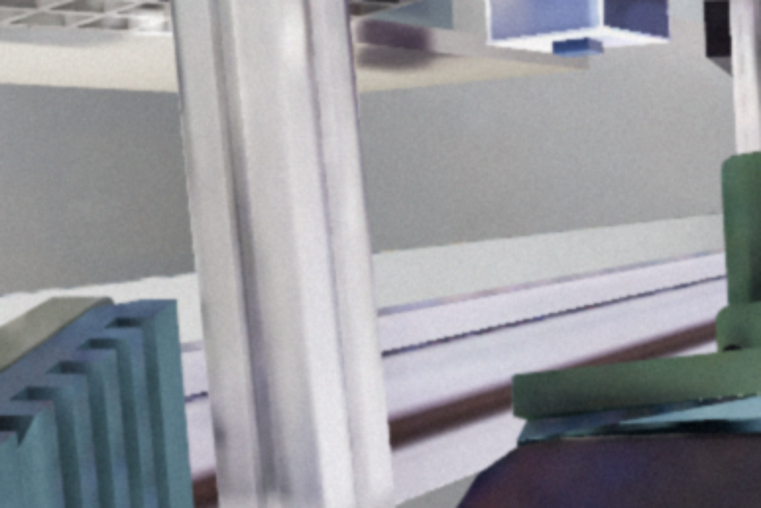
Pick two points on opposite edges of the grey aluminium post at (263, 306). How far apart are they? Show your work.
Actual size ~ 6.0 cm
Edges: (200, 313), (375, 296)
Size in the image = sqrt((375 - 200)**2 + (313 - 296)**2) = 176 px
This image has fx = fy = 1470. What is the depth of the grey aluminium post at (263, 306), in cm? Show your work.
Depth = focal length * actual size / size in the image = 1470 * 6.0 / 176 = 50.1 cm
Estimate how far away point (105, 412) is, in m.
0.07
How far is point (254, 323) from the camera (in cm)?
49.8
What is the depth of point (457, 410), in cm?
68.4
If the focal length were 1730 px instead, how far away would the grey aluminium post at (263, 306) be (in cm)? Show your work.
Depth = focal length * actual size / size in the image = 1730 * 6.0 / 176 = 59.0 cm
